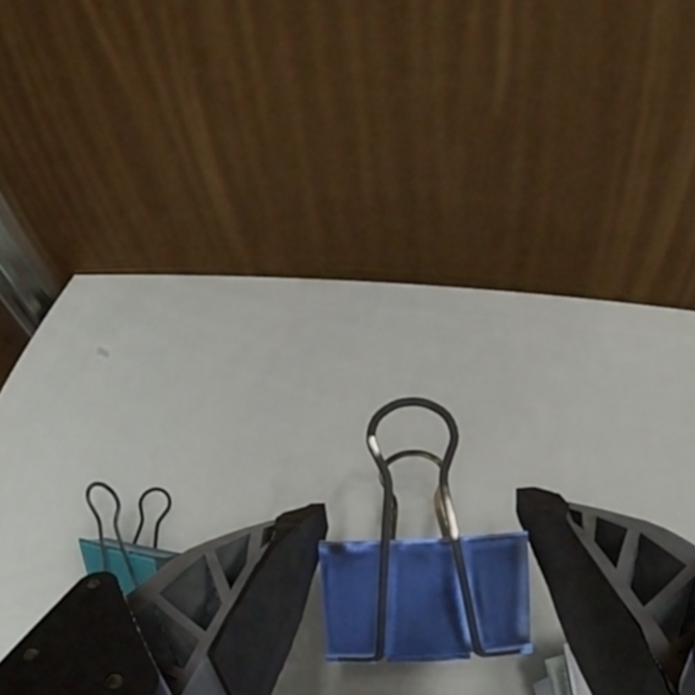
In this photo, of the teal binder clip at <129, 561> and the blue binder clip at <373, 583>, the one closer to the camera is the blue binder clip.
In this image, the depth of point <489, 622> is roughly 9.7 cm.
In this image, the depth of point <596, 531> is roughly 8.3 cm.
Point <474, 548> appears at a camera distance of 10.3 cm.
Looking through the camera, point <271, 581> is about 8.0 cm away.
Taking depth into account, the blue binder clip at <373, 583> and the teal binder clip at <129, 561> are 10.8 cm apart.
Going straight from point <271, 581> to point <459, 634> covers 5.2 cm.
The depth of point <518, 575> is 9.9 cm.
